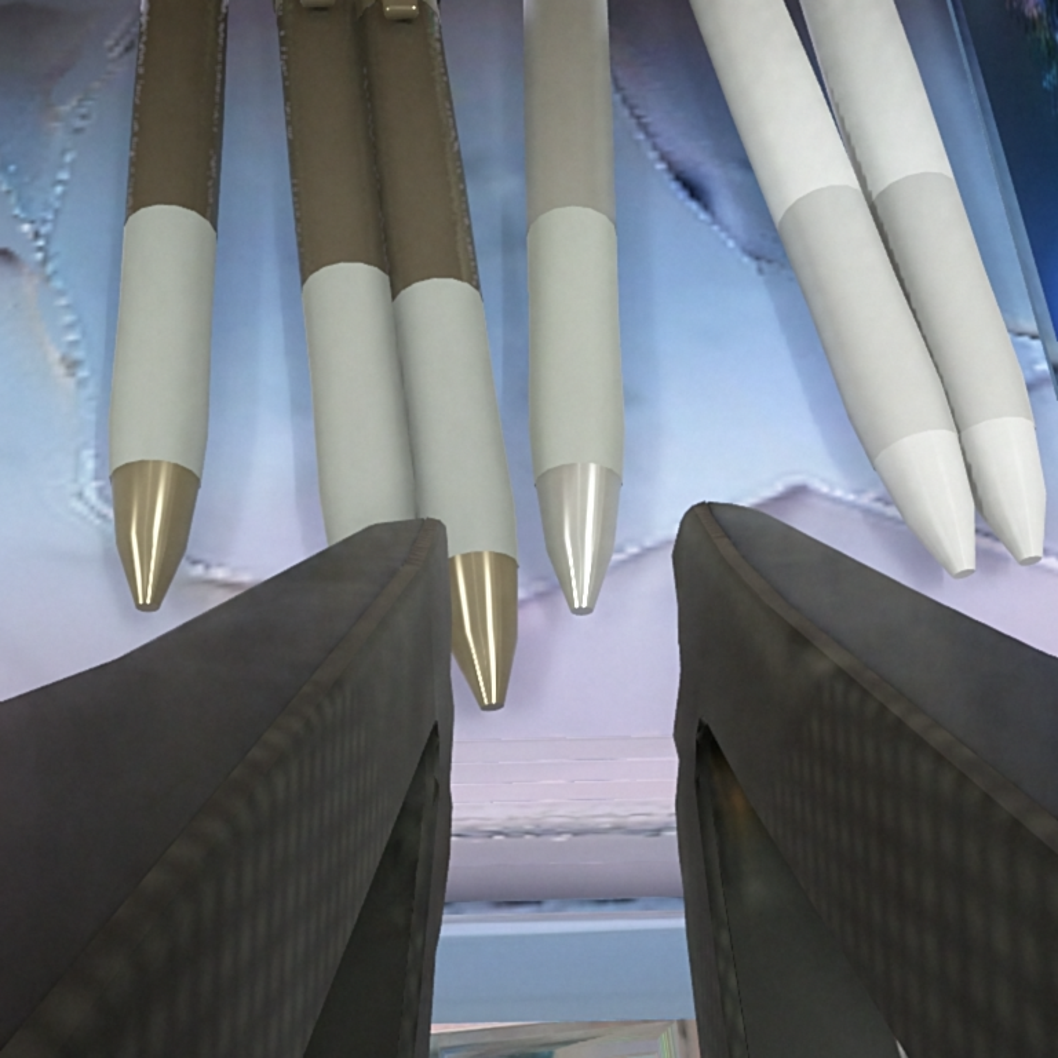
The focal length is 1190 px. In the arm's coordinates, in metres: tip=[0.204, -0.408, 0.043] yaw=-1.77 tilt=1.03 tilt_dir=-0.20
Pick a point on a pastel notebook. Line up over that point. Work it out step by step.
Pastel notebook: pixel (657, 766)
Where the gripper would land: (545, 936)
Gap right in the image ≈ 0.012 m
Gap up in the image ≈ 0.005 m
Image right, in the arm's axes = (cos(yaw), sin(yaw)) = (cos(-1.77), sin(-1.77)) = (-0.198, -0.980)
Image up, in the arm's axes = (-sin(yaw), cos(yaw)) = (0.980, -0.198)
Move = gap right × image right + gap up × image up = 0.012 × (-0.198, -0.980) + 0.005 × (0.980, -0.198) = (0.003, -0.013) m
Goal = tip + move = (0.204, -0.408) + (0.003, -0.013) = (0.207, -0.421) m
Distance to move = √(0.003² + (-0.013)²) = 0.013 m
Lined up to begin with (within 0.02 m)? 0.013 < 0.02, so yes
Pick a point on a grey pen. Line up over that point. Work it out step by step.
Grey pen: pixel (579, 32)
Where the gripper would land: (545, 936)
Gap right in the image ≈ 0.005 m
Gap up in the image ≈ 0.096 m
Image right, in the arm's axes = (cos(yaw), sin(yaw)) = (cos(-1.77), sin(-1.77)) = (-0.198, -0.980)
Image up, in the arm's axes = (-sin(yaw), cos(yaw)) = (0.980, -0.198)
Move = gap right × image right + gap up × image up = 0.005 × (-0.198, -0.980) + 0.096 × (0.980, -0.198) = (0.093, -0.024) m
Goal = tip + move = (0.204, -0.408) + (0.093, -0.024) = (0.297, -0.432) m
Distance to move = √(0.093² + (-0.024)²) = 0.096 m
Lined up to begin with (within 0.02 m)? 0.096 ≥ 0.02, so no
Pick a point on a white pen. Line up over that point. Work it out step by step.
White pen: pixel (915, 447)
Where the gripper would land: (545, 936)
Gap right in the image ≈ 0.039 m
Gap up in the image ≈ 0.033 m
Image right, in the arm's axes = (cos(yaw), sin(yaw)) = (cos(-1.77), sin(-1.77)) = (-0.198, -0.980)
Image up, in the arm's axes = (-sin(yaw), cos(yaw)) = (0.980, -0.198)
Move = gap right × image right + gap up × image up = 0.039 × (-0.198, -0.980) + 0.033 × (0.980, -0.198) = (0.025, -0.045) m
Goal = tip + move = (0.204, -0.408) + (0.025, -0.045) = (0.229, -0.453) m
Distance to move = √(0.025² + (-0.045)²) = 0.051 m
Lined up to begin with (within 0.02 m)? 0.051 ≥ 0.02, so no
